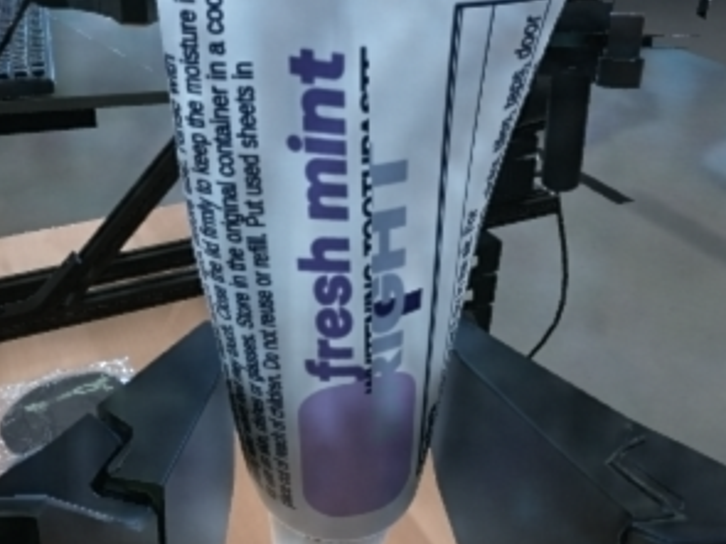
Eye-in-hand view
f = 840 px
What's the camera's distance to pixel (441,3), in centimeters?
Approximately 6.4cm.
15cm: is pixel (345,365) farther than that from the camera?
No
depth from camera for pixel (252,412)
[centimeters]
Around 8.7cm.
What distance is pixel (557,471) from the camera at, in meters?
The depth is 0.074m.
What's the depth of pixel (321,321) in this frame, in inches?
About 3.1in from the camera.
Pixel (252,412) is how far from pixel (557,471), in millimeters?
Just about 30mm.
